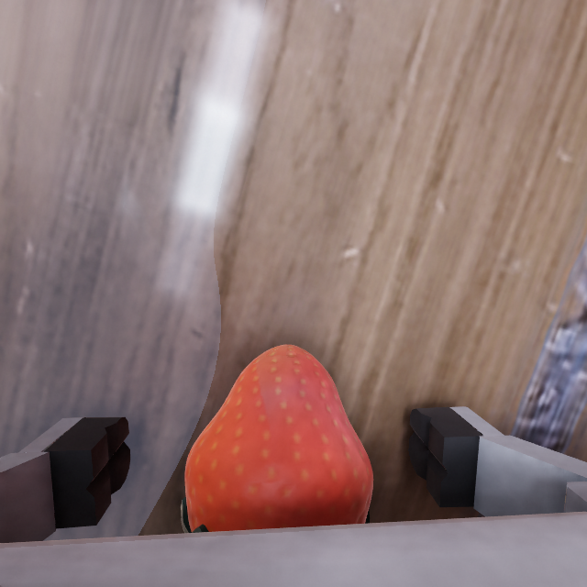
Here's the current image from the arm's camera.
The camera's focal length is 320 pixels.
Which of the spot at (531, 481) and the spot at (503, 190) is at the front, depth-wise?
the spot at (531, 481)

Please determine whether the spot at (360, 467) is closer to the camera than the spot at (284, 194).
yes

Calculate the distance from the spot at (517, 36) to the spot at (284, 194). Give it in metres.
0.077m

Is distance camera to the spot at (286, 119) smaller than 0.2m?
yes

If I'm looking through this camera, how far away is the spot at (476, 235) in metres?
0.093m

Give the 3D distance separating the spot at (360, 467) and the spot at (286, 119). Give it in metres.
0.086m

